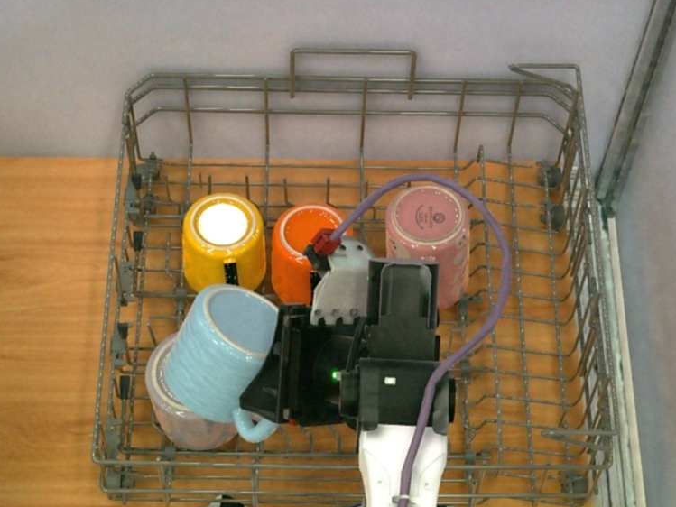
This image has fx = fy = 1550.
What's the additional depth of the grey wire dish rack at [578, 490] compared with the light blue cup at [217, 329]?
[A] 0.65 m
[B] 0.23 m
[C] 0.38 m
B
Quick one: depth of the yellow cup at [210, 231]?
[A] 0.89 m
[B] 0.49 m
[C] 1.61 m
C
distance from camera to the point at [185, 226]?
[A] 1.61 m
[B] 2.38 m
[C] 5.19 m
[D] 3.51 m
A
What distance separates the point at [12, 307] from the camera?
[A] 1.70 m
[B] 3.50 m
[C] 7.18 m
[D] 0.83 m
A
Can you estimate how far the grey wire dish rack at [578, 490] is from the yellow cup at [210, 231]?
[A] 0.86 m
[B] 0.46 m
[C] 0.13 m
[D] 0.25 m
B
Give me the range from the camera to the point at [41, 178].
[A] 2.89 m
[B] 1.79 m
B
